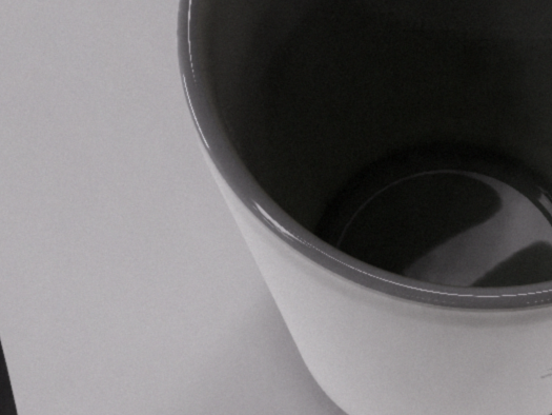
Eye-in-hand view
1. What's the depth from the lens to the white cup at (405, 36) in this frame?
26.0 cm
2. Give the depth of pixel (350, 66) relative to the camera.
26.1 cm
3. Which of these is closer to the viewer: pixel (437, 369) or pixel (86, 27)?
pixel (437, 369)
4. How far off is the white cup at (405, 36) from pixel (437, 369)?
7.8 cm
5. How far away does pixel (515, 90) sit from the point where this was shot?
27.4 cm
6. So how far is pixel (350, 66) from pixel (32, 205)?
9.6 cm
